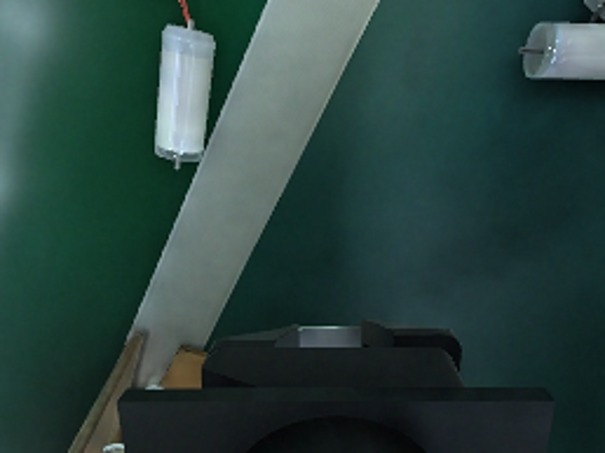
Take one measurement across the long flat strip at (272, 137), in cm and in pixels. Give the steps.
True size ≈ 4.0 cm
Endpoints: (220, 111), (302, 152)
Apparent size = √((302 − 220)² + (152 − 111)²) = 92 px
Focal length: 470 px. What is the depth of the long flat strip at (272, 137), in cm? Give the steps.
Depth = focal length × true size ÷ apparent size = 470 × 4.0 ÷ 92 = 20.4 cm
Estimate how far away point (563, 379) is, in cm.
27.9
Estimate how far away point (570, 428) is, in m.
0.296
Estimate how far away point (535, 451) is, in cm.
11.4
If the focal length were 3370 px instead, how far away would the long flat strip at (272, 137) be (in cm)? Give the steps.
Depth = focal length × true size ÷ apparent size = 3370 × 4.0 ÷ 92 = 146.5 cm
